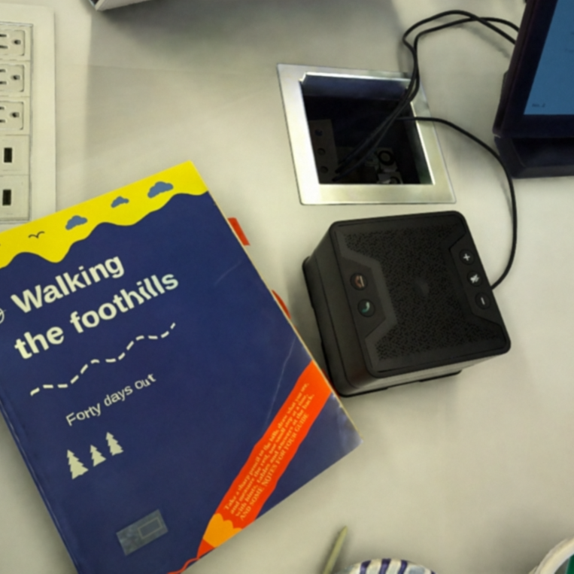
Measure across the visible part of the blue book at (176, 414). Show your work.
Actual size ≈ 23.9 cm
Endpoints: (75, 205), (234, 534)
Size in pixels = sqrt((234 - 75)^2 + (534 - 205)^2) = 365 px
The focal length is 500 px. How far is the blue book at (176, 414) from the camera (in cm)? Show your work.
Distance = focal length * actual size / size in pixels = 500 * 23.9 / 365 = 32.7 cm
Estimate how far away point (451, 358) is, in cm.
34.6
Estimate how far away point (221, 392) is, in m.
0.324
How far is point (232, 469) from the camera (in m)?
0.309
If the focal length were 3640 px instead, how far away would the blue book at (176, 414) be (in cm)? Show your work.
Distance = focal length * actual size / size in pixels = 3640 * 23.9 / 365 = 238.3 cm
